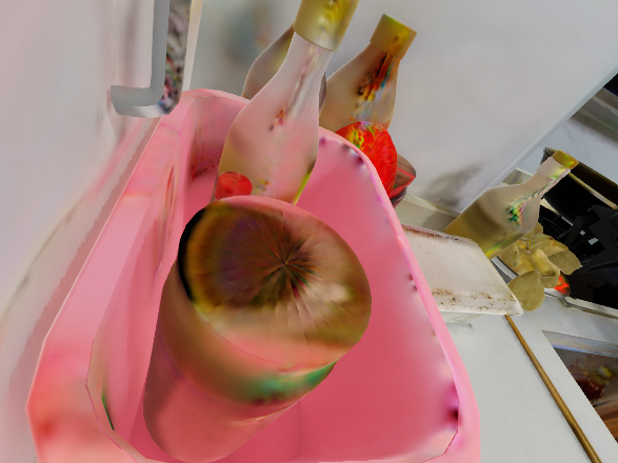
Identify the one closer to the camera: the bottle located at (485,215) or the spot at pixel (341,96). the spot at pixel (341,96)
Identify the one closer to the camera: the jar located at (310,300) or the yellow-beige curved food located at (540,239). the jar
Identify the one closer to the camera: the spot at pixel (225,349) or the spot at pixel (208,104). the spot at pixel (225,349)
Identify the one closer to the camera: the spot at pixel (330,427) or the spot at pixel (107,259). the spot at pixel (107,259)
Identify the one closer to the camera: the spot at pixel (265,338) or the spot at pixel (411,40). the spot at pixel (265,338)
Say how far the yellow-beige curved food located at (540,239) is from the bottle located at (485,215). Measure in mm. approximately 207 mm
